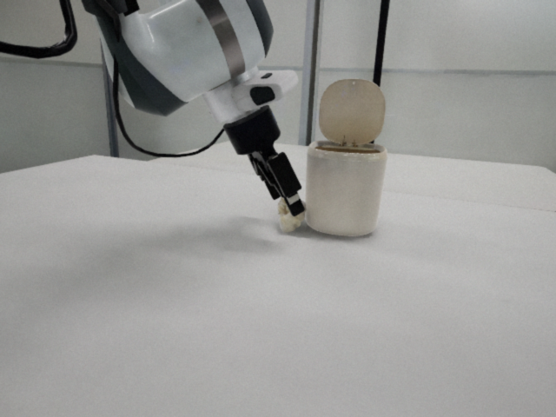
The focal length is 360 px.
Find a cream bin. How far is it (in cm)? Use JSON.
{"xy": [347, 155], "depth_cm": 54.9}
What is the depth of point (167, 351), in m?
0.334
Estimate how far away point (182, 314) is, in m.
0.388
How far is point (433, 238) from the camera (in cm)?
60.5
